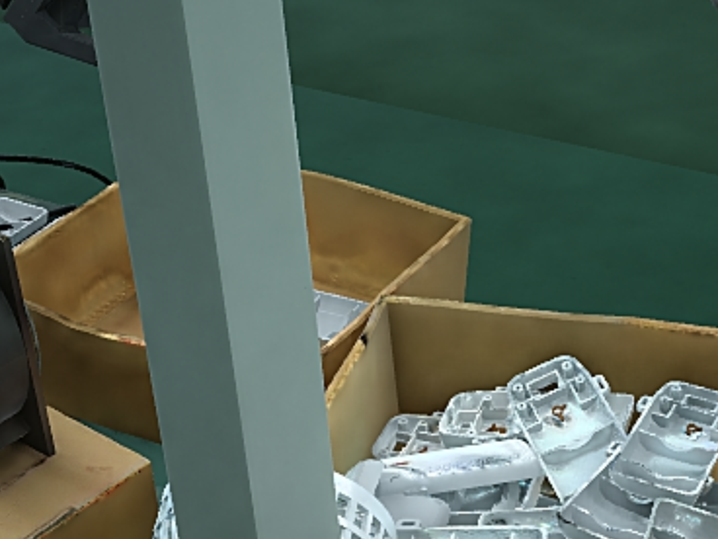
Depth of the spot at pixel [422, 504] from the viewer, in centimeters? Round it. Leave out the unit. 84
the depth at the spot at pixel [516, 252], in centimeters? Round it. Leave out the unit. 258
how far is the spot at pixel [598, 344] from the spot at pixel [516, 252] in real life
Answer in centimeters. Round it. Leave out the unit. 168
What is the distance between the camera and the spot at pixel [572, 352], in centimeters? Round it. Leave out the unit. 91
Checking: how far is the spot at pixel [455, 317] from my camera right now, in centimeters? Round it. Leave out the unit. 92
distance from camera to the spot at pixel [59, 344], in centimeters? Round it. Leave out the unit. 96
